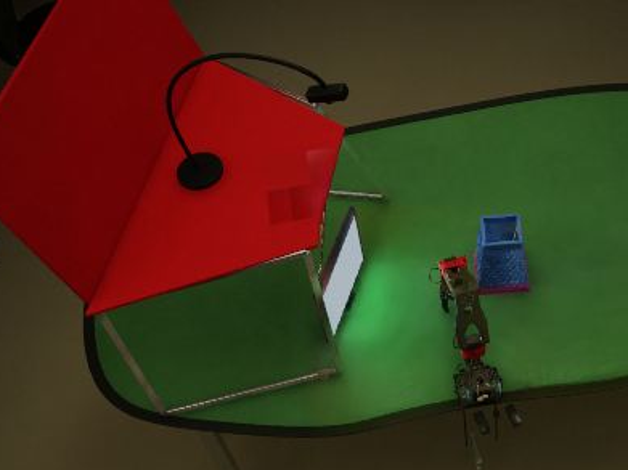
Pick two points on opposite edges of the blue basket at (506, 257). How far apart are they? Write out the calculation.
Actual size ≈ 19.3 cm
Edges: (494, 215), (504, 293)
Size in pixels = sqrt((504 - 494)^2 + (293 - 215)^2) = 79 px
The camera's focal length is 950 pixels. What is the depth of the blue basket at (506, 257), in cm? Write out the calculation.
Depth = focal length * actual size / size in pixels = 950 * 19.3 / 79 = 232.1 cm
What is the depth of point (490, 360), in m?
2.173
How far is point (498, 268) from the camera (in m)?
2.234
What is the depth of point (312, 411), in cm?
216.4
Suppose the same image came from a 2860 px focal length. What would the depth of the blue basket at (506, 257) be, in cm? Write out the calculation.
Depth = focal length * actual size / size in pixels = 2860 * 19.3 / 79 = 698.7 cm
